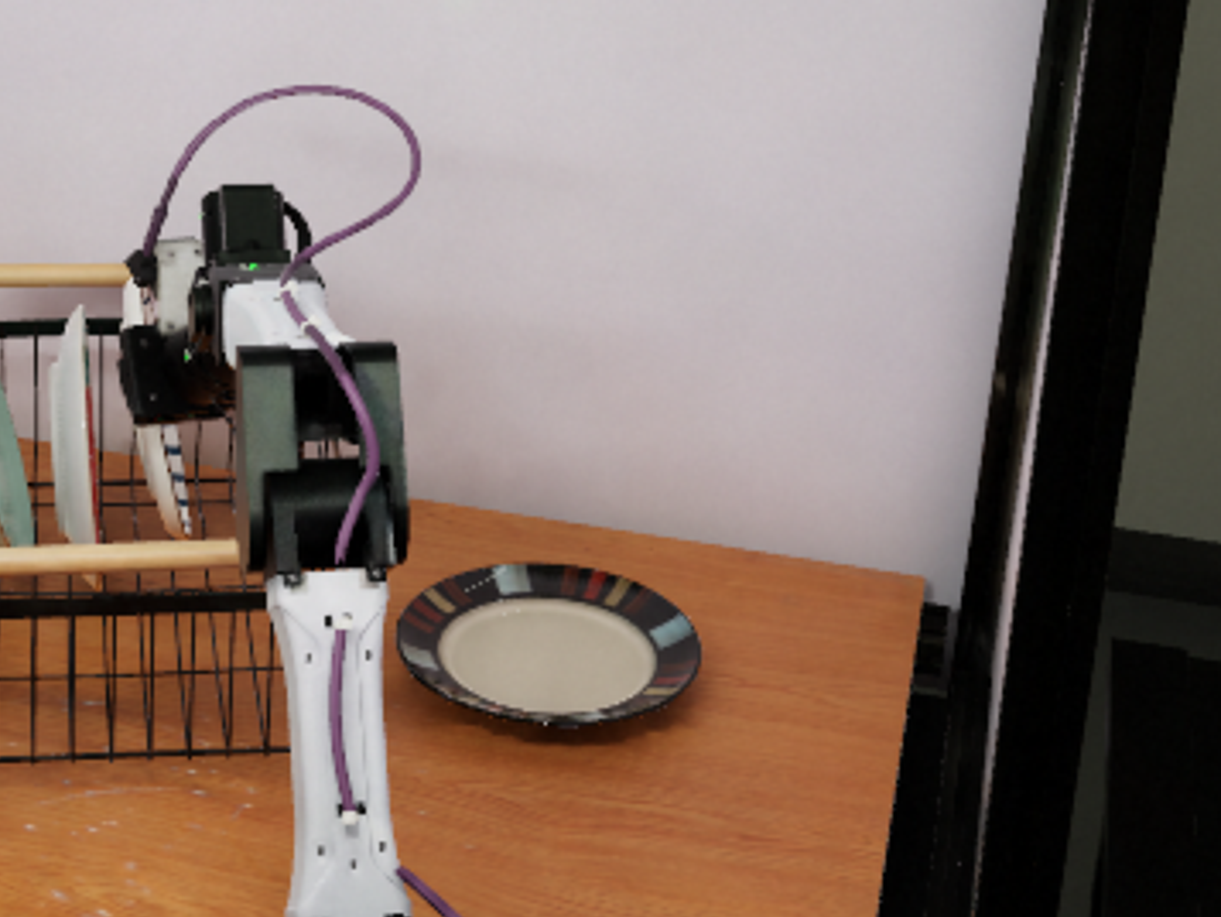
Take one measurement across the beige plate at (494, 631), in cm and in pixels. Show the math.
Actual size: about 22.2 cm
Edge pixels: (397, 643), (700, 643)
Apparent size = 700 - 397 = 303 px
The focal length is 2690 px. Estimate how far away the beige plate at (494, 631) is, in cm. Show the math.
Depth = focal length * actual size / apparent size = 2690 * 22.2 / 303 = 197.1 cm
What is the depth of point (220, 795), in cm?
181.4
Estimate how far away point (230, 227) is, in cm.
178.3
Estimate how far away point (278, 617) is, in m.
1.478
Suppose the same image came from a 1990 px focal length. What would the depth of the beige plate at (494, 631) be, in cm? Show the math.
Depth = focal length * actual size / apparent size = 1990 * 22.2 / 303 = 145.8 cm
